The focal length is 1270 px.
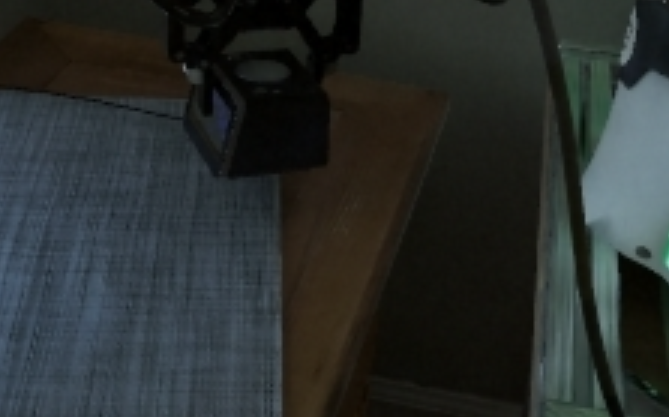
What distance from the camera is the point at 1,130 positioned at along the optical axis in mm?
1061

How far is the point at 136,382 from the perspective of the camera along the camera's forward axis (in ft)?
2.609

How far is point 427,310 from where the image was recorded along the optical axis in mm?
1638

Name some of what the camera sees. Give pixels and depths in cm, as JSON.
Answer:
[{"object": "grey placemat", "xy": [19, 274], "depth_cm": 88.8}, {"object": "black box", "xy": [247, 118], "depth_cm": 90.6}]

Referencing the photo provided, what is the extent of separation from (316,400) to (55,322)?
0.602 ft

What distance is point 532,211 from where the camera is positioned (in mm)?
1532

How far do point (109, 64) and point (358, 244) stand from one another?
35.9 centimetres

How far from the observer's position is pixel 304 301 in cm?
88.7

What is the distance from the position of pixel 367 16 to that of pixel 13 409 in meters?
0.809

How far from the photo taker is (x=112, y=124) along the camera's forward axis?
1.088 m

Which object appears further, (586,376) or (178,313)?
(178,313)

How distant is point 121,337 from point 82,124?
11.84 inches

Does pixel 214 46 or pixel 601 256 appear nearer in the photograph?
pixel 601 256

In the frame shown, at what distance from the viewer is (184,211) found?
0.975 m

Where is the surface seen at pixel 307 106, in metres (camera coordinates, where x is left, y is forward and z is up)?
(0.019, 0.919, 0.073)

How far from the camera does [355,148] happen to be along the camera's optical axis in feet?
3.571

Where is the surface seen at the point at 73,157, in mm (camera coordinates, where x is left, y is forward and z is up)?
(208, 1034, 40)
